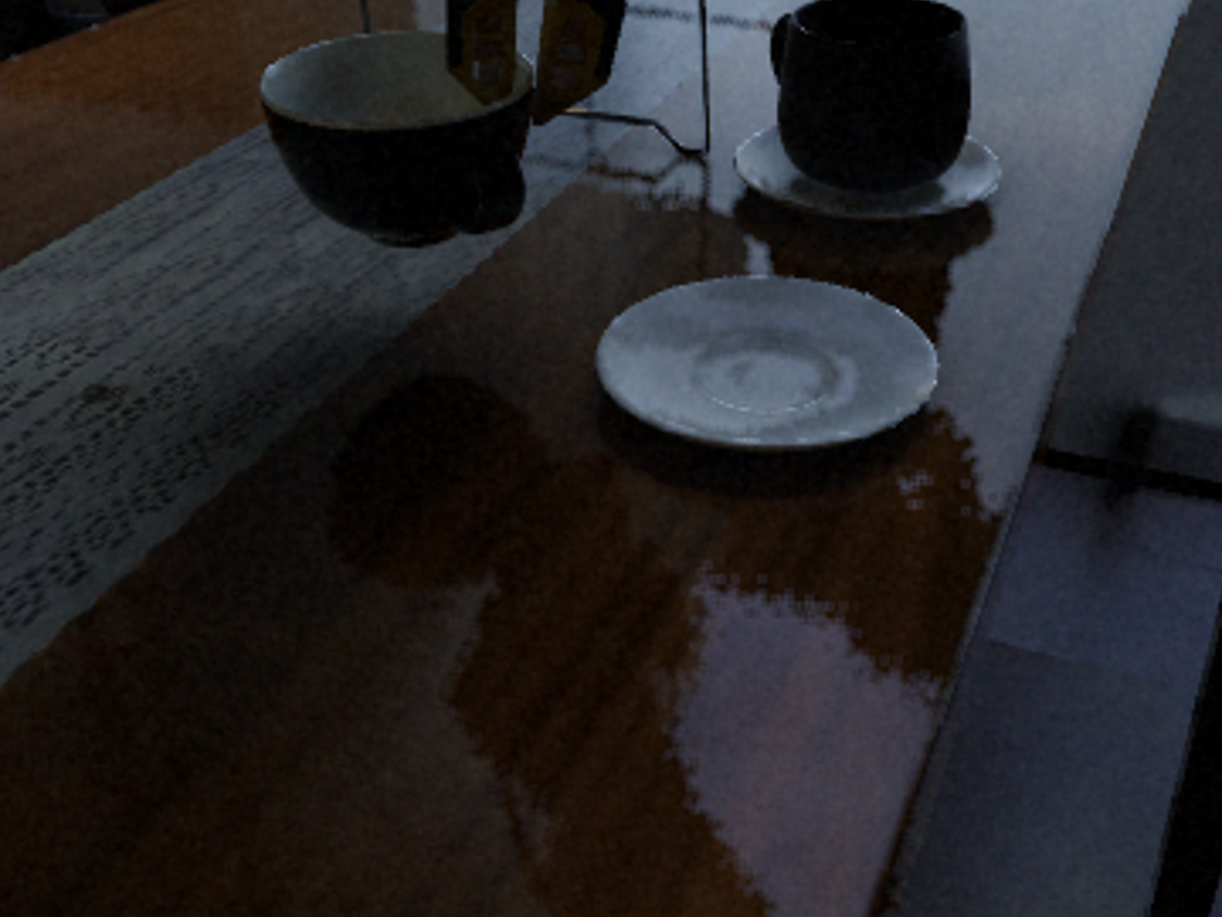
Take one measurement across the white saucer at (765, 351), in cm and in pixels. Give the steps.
Physical size: about 12.8 cm
Edges: (598, 363), (936, 363)
Size in pixels = 936 - 598 = 338 px
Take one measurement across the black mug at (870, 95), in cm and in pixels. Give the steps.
Physical size: about 9.1 cm
Edges: (777, 95), (970, 95)
Size in pixels = 970 - 777 = 193 px
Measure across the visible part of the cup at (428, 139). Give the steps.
Physical size: about 9.3 cm
Edges: (272, 139), (525, 139)
Size in pixels = 525 - 272 = 253 px
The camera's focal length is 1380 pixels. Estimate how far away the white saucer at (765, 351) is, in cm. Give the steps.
Distance = focal length * physical size / size in pixels = 1380 * 12.8 / 338 = 52.3 cm
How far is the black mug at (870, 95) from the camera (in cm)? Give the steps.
Distance = focal length * physical size / size in pixels = 1380 * 9.1 / 193 = 65.1 cm
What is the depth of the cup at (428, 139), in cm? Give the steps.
Distance = focal length * physical size / size in pixels = 1380 * 9.3 / 253 = 50.7 cm
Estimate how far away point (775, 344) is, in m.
0.551
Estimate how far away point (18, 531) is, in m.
0.457
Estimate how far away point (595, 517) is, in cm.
46.0
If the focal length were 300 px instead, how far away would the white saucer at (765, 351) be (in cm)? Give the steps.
Distance = focal length * physical size / size in pixels = 300 * 12.8 / 338 = 11.4 cm
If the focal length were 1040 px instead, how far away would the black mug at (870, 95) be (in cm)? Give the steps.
Distance = focal length * physical size / size in pixels = 1040 * 9.1 / 193 = 49.0 cm
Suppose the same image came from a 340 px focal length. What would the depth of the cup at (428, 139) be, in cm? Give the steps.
Distance = focal length * physical size / size in pixels = 340 * 9.3 / 253 = 12.5 cm
